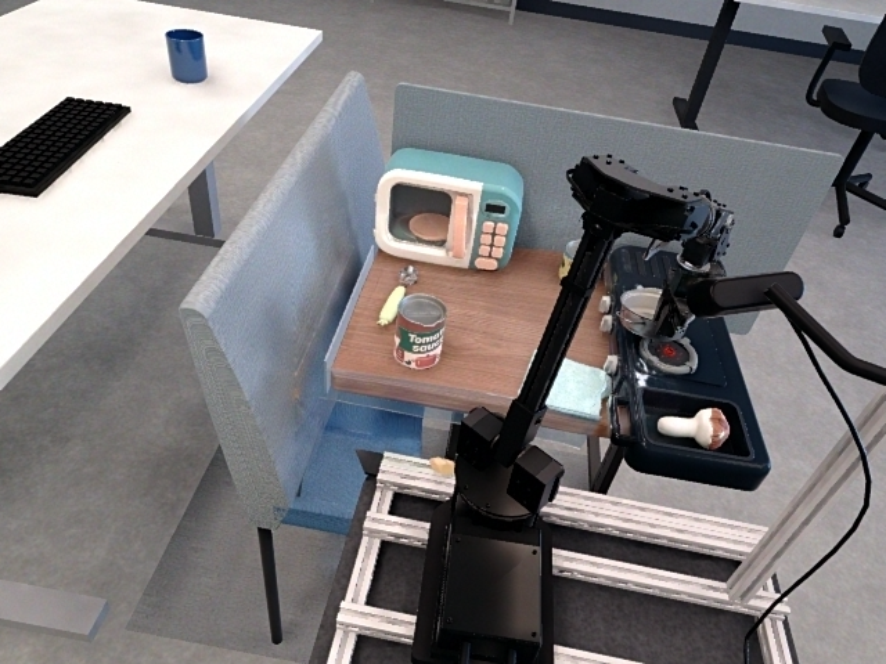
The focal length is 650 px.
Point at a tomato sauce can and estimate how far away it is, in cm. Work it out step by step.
Location: (418, 336)
Edges: (416, 369), (423, 293)
Size in the image = √((423 - 416)² + (369 - 293)²) = 76 px
Actual size ≈ 10.5 cm
Distance from the camera = focal length · actual size / size in the image = 650 · 10.5 / 76 = 89.8 cm
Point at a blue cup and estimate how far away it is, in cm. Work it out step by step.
Location: (182, 68)
Edges: (183, 29), (190, 84)
Size in the image = √((190 - 183)² + (84 - 29)²) = 55 px
Actual size ≈ 12.4 cm
Distance from the camera = focal length · actual size / size in the image = 650 · 12.4 / 55 = 146.5 cm
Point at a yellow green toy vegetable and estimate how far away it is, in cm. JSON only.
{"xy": [388, 316], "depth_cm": 96.0}
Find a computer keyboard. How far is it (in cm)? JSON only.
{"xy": [35, 145], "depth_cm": 114.4}
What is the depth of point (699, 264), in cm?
77.1
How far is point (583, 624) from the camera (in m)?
0.692
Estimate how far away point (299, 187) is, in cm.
98.3
